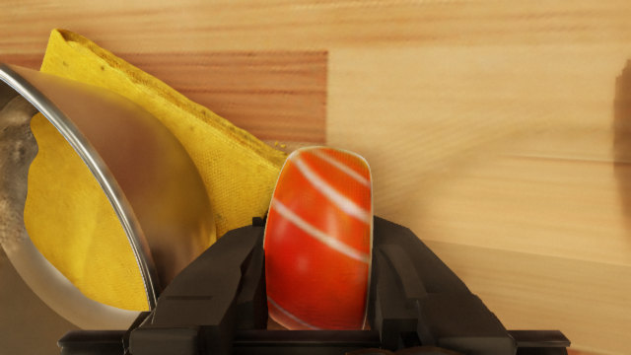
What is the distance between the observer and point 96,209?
133 millimetres

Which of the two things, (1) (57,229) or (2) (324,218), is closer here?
(2) (324,218)

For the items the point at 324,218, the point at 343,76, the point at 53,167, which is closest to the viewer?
the point at 324,218

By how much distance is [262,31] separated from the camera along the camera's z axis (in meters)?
0.108

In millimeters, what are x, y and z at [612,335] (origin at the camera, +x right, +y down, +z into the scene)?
(89, 48, 101)

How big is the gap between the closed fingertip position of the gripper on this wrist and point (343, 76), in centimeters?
5.6

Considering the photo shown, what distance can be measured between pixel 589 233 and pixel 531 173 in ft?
0.077

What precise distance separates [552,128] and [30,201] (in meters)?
0.194

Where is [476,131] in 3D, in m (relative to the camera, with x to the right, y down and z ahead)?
(0.047, -0.013, 0.098)

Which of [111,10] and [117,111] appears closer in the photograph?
[117,111]

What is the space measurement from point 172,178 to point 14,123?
0.081 metres

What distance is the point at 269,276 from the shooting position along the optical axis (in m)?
0.088

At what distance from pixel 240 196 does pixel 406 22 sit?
0.074 m

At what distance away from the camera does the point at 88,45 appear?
0.123m

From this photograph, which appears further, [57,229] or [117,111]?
[57,229]

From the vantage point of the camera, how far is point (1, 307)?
5.16 inches

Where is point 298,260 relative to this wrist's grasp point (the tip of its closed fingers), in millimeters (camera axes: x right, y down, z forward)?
(-5, -3, -20)

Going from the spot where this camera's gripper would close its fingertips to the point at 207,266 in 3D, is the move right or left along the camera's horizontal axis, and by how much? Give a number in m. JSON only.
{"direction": "left", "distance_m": 0.025}

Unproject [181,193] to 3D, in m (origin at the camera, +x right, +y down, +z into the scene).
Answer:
(-0.039, 0.005, 0.098)

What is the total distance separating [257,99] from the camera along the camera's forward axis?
4.51 inches

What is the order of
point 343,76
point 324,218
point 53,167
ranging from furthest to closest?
point 53,167 → point 343,76 → point 324,218

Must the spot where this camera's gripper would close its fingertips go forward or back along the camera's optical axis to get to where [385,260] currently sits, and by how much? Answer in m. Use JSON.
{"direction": "back", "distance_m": 0.025}

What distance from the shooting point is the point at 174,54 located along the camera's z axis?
4.70 inches

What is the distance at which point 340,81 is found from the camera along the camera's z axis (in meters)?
0.105

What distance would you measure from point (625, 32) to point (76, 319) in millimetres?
206

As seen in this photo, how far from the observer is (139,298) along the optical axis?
0.456 ft
